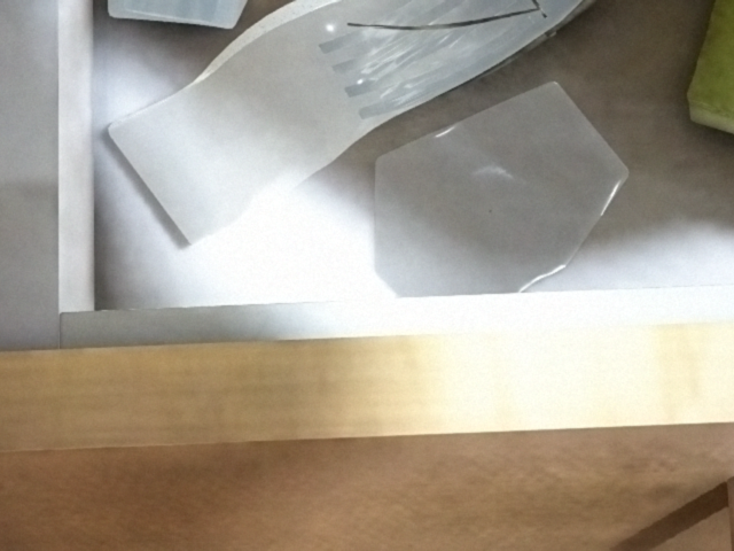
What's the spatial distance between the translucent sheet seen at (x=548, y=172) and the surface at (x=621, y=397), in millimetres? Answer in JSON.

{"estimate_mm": 106}

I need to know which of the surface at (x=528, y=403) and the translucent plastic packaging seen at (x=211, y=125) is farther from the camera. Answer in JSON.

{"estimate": "translucent plastic packaging seen at (x=211, y=125)"}

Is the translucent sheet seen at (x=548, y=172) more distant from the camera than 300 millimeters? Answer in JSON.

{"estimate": true}

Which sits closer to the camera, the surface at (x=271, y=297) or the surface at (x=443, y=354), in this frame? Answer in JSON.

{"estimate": "surface at (x=443, y=354)"}

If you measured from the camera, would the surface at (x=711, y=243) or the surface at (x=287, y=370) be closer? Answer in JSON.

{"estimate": "surface at (x=287, y=370)"}

